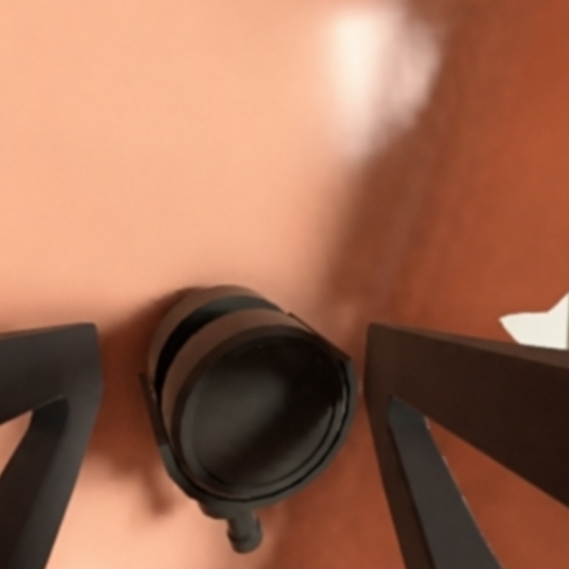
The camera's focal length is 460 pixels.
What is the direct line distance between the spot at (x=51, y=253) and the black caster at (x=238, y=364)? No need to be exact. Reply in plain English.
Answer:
5 cm or so.
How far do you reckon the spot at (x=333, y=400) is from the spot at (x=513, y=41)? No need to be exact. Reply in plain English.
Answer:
10 cm or so.
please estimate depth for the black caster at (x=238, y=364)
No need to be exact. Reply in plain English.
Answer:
About 8 cm from the camera.
